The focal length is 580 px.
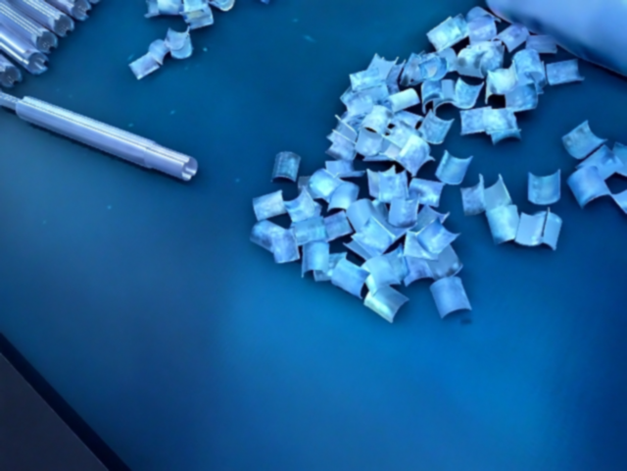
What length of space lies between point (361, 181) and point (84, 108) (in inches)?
6.12

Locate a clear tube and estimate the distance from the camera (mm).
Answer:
(48, 116), 284 mm

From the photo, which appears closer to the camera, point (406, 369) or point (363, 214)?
point (406, 369)

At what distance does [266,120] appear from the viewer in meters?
0.268

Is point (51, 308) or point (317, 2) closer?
point (51, 308)

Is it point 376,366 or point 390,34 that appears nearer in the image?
point 376,366

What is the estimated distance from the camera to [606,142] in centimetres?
22.4

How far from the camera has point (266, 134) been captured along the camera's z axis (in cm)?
26.3

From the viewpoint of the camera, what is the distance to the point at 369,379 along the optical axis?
0.652 feet

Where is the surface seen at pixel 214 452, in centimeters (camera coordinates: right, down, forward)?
(-3.4, 7.4, 19.8)

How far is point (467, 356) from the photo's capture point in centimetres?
19.5

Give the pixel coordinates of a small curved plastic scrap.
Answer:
(363, 79)

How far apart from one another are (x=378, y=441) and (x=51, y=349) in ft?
0.441

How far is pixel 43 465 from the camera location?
62.9cm

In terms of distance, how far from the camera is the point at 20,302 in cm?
24.7

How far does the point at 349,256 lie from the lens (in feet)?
0.734

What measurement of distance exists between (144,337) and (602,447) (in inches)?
6.39

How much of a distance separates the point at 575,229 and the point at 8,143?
0.885 feet

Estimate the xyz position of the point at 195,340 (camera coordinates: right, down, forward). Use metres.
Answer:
(-0.045, 0.040, 0.220)
